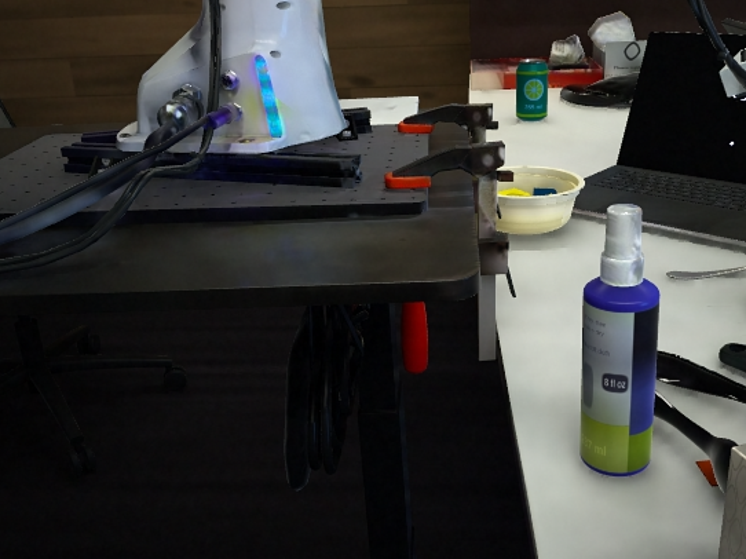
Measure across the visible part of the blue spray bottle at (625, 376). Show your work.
Real size ≈ 4.9 cm
Edge pixels: (582, 375), (655, 378)
Apparent size = √((655 − 582)² + (378 − 375)²) = 73 px
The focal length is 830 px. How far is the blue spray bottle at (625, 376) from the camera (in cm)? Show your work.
Depth = focal length × real size ÷ apparent size = 830 × 4.9 ÷ 73 = 55.7 cm
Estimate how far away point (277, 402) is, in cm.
215.7
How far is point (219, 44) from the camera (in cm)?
74.3
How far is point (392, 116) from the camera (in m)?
1.036
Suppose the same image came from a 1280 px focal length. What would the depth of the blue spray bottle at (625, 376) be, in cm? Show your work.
Depth = focal length × real size ÷ apparent size = 1280 × 4.9 ÷ 73 = 85.9 cm
